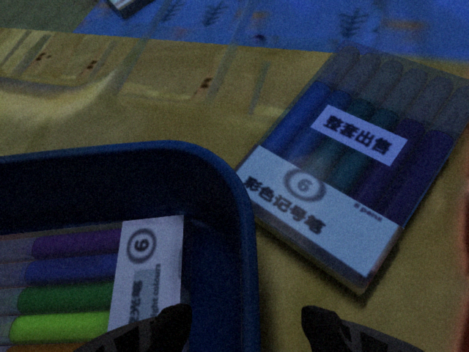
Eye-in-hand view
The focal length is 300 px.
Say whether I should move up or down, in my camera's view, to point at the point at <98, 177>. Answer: up
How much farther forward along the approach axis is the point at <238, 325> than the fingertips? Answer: 44 millimeters
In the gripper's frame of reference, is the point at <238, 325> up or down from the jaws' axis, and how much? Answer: 21 millimeters down
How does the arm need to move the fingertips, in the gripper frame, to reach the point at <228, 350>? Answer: 6 millimeters to the left, then 32 millimeters down, then 40 millimeters forward
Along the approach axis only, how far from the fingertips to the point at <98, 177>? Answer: 58 millimeters
